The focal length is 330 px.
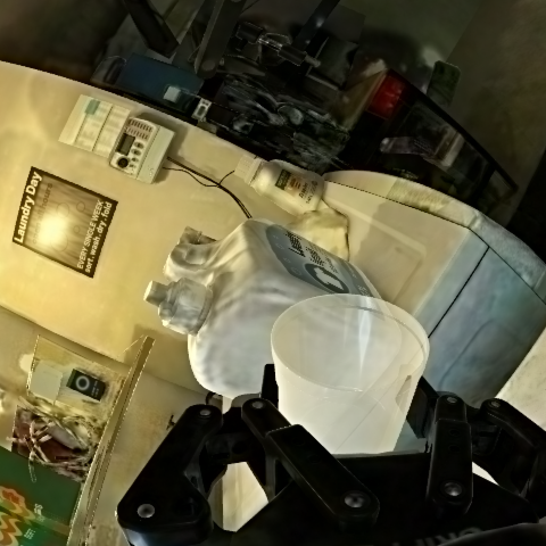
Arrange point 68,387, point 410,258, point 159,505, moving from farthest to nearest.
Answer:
point 68,387, point 410,258, point 159,505

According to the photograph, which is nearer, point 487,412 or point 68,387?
point 487,412

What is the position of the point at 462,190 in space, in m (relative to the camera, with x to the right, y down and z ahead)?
(0.959, -0.457, 1.488)

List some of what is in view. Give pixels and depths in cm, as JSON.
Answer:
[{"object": "white bottle", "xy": [281, 175], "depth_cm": 80.7}]

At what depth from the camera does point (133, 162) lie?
37.04 inches

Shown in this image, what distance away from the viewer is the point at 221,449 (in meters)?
0.10

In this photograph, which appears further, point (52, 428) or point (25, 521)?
point (52, 428)

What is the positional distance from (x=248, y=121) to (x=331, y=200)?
2.448 feet

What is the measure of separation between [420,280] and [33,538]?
2.448 feet

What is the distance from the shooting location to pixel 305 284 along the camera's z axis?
0.29 m

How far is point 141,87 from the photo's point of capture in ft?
3.61

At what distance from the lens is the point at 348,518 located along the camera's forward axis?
55mm

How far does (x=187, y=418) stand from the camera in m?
0.10

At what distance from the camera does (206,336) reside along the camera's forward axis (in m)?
0.29

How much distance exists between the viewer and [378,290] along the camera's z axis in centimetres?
41.7

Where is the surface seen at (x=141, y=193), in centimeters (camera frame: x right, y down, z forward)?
(-42.5, -26.5, 100.7)

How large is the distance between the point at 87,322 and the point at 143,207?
488mm

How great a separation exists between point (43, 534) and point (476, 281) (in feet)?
2.66
